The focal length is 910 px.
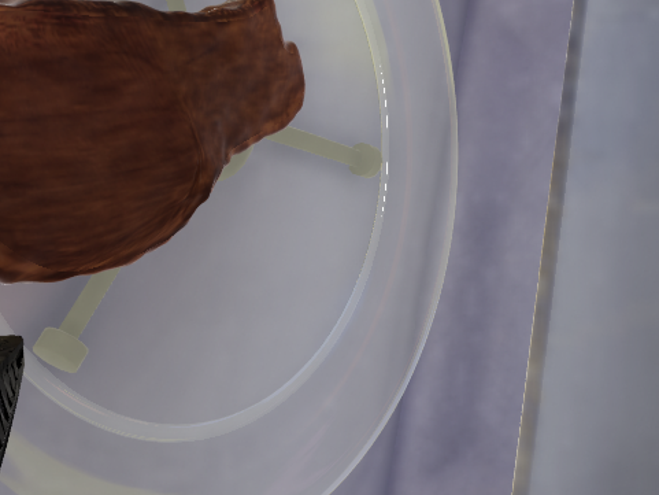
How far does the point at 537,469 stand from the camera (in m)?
0.064

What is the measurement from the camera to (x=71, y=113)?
0.202 metres

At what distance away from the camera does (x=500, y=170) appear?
37.2cm

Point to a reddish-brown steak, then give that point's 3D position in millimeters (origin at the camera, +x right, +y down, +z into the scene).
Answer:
(99,184), at (-53, -15, 211)

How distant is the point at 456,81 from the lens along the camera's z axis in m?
0.390

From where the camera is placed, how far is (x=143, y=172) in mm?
220

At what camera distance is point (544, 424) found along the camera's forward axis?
65mm

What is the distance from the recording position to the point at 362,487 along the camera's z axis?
13.61 inches

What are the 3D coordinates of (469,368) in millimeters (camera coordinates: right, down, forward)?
(54, 46, 358)

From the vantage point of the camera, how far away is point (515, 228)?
0.364 meters

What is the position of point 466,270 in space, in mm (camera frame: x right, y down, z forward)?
(55, 9, 366)
